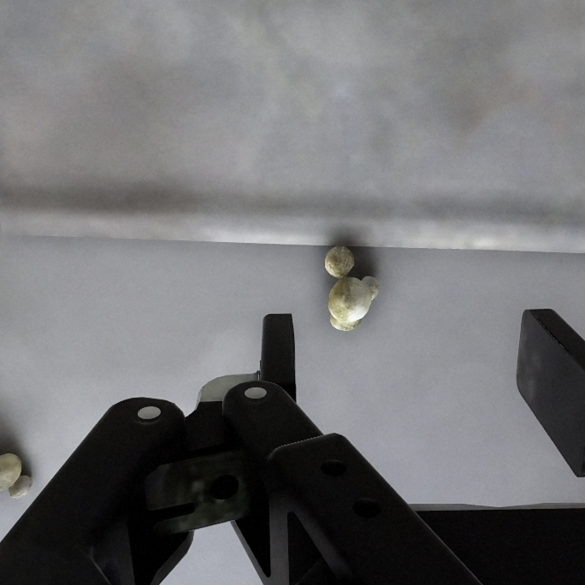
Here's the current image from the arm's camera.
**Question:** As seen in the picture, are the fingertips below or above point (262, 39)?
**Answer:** below

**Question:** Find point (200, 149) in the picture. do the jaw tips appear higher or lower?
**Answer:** lower

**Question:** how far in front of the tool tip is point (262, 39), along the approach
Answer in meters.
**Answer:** 0.041m

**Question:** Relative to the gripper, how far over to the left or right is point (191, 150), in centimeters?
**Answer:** left 5.6cm

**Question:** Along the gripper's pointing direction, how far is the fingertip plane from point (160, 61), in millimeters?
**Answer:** 41mm

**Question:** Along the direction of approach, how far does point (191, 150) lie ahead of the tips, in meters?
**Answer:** 0.040m

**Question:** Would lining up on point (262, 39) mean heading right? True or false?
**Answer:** false

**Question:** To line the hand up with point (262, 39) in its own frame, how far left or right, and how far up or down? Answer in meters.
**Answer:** left 0.036m, then up 0.070m

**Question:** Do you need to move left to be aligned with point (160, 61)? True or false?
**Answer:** true

